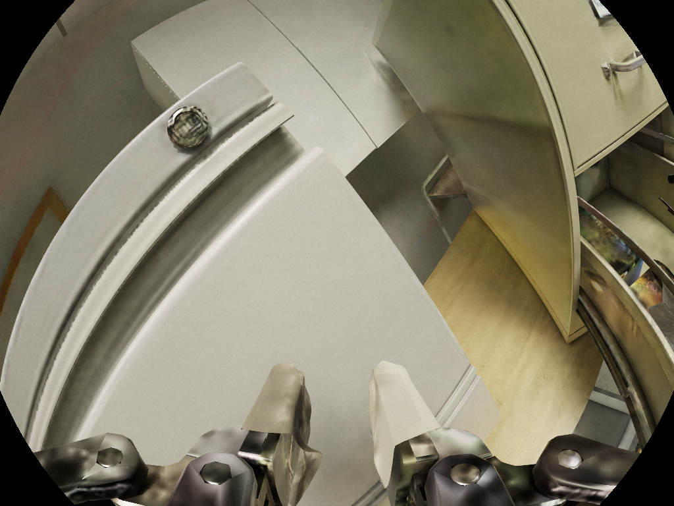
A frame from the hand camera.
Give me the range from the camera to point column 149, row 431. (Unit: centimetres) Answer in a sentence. Point column 149, row 431 is at a depth of 8.7 centimetres.
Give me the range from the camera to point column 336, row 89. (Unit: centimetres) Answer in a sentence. Point column 336, row 89 is at a depth of 66.3 centimetres.
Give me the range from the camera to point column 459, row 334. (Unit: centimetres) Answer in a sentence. Point column 459, row 334 is at a depth of 62.6 centimetres.
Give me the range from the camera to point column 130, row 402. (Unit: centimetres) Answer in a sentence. Point column 130, row 402 is at a depth of 8.3 centimetres.
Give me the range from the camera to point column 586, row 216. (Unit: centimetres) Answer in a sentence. Point column 586, row 216 is at a depth of 30.4 centimetres.
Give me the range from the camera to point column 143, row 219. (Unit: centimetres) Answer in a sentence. Point column 143, row 219 is at a depth of 9.0 centimetres.
